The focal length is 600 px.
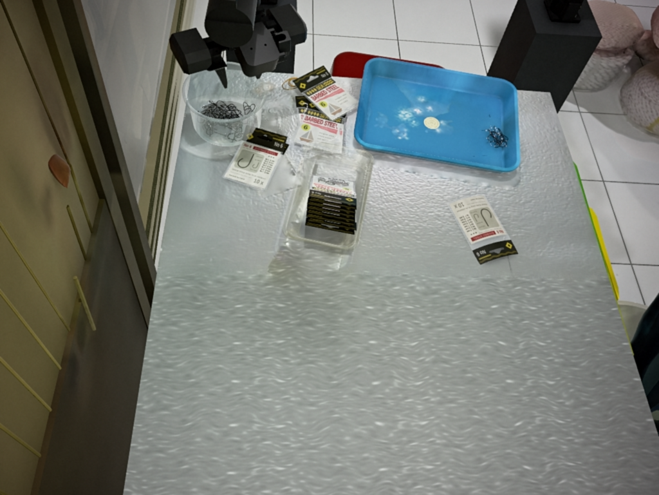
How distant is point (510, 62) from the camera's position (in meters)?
1.331

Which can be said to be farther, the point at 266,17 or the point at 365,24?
the point at 365,24

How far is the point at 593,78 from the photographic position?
2.218 metres

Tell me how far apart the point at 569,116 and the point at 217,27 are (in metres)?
1.782

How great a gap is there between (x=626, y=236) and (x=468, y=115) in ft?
3.658

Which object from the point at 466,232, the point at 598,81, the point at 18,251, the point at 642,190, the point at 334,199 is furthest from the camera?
the point at 598,81

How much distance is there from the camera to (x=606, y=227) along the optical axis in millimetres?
1913

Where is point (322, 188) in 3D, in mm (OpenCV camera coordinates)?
(-11, -88, 893)

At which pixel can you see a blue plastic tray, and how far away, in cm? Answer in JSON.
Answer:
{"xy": [431, 115], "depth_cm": 104.6}

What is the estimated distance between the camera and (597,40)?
122.7cm

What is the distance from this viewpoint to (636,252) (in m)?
1.872

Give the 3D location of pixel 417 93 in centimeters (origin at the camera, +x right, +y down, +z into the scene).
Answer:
(15.7, -27.5, 107.2)

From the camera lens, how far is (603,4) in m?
2.206

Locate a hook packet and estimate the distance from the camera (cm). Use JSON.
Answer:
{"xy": [242, 169], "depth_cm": 94.0}

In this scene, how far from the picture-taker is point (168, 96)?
1.773 m

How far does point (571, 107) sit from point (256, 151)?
5.336 feet

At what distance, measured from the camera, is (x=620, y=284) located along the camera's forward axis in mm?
1804

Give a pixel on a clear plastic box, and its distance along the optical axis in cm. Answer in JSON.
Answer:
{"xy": [292, 225], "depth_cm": 88.3}

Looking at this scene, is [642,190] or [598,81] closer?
[642,190]

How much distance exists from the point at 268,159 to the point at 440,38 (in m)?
1.615
